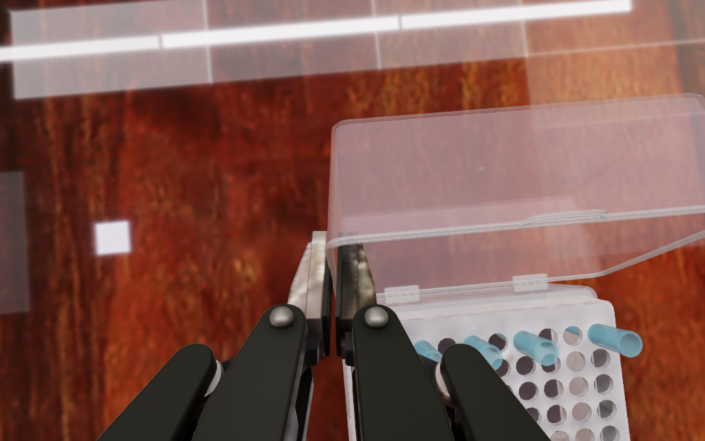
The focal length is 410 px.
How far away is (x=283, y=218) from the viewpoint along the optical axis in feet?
0.758

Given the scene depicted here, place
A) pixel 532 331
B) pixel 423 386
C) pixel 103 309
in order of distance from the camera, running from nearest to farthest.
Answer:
1. pixel 423 386
2. pixel 532 331
3. pixel 103 309

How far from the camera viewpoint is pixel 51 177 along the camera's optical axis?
22.9 cm

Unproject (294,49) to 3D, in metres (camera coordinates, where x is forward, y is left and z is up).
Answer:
(0.237, 0.033, 0.098)

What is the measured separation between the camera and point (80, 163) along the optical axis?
0.755 ft

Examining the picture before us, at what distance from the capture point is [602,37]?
242 millimetres

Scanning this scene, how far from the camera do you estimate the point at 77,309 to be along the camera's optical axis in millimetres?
225

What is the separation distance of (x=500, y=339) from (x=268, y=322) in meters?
0.165

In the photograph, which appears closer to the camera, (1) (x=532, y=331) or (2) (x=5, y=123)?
(1) (x=532, y=331)

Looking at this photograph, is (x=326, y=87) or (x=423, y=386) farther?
(x=326, y=87)

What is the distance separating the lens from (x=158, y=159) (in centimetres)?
23.1

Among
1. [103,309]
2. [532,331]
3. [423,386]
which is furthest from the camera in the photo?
[103,309]

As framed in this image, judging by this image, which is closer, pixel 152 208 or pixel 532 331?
pixel 532 331

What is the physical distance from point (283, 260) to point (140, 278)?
78 millimetres

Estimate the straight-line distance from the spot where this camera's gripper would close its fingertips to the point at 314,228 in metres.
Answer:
0.087

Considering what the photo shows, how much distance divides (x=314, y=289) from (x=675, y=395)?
0.233 meters

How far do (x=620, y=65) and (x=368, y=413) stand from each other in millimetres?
254

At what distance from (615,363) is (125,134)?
0.266m

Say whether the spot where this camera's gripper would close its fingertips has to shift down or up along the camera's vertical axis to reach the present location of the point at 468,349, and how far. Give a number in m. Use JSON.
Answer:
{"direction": "down", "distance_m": 0.019}

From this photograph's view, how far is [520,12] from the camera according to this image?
0.242 meters

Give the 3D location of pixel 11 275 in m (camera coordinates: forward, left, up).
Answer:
(0.225, 0.185, -0.030)

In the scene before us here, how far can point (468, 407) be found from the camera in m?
0.089

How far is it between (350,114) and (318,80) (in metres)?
0.027

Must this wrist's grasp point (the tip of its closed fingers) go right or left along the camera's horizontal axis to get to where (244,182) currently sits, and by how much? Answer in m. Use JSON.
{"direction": "left", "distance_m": 0.055}

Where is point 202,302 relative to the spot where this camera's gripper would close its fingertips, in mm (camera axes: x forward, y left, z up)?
(81, 76, -33)

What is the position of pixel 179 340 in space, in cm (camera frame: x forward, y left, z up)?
(22.6, 9.4, -6.5)

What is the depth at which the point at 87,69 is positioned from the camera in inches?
9.19
